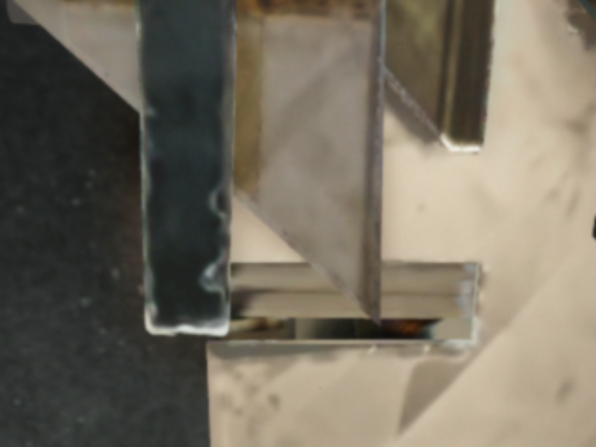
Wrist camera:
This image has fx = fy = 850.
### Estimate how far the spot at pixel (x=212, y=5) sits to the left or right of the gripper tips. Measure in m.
left: 0.013 metres

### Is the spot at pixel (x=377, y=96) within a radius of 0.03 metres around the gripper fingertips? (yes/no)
no

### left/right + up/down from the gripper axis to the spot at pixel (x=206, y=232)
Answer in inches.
left: 0.7 inches / down: 1.6 inches

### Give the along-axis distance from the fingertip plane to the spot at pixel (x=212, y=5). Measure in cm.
6.2 centimetres

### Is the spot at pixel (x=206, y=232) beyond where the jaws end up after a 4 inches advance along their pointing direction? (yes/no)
no

